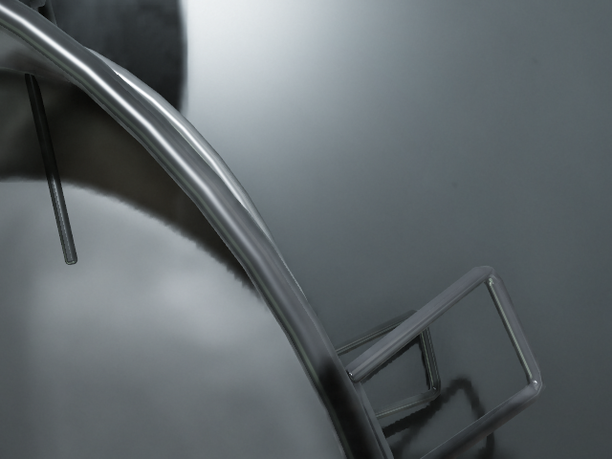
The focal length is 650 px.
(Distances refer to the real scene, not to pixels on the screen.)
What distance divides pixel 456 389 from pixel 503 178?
0.070 metres

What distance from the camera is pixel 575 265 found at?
0.207 metres

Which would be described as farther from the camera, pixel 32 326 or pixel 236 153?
pixel 236 153

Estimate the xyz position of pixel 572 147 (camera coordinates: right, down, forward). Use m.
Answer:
(0.085, -0.026, 0.207)

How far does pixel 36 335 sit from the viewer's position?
0.137 metres

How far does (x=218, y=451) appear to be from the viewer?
13.7cm

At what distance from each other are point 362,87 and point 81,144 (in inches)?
3.98

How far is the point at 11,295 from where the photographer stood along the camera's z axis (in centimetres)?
13.7

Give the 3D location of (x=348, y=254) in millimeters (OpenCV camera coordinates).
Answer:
(14, 8, 209)

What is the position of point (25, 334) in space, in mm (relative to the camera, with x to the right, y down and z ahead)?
(-60, 22, 137)

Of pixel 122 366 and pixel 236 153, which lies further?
pixel 236 153

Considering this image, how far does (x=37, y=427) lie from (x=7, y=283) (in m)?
0.031

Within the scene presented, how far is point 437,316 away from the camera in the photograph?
0.107 meters

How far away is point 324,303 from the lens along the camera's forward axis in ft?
0.686

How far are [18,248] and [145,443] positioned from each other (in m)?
0.049

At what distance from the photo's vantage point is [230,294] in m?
0.136

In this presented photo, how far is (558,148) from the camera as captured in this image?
207 mm

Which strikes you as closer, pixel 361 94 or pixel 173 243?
pixel 173 243

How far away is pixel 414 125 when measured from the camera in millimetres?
208

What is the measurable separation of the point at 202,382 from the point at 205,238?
0.030 meters

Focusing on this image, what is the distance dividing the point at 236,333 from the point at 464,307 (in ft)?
0.319
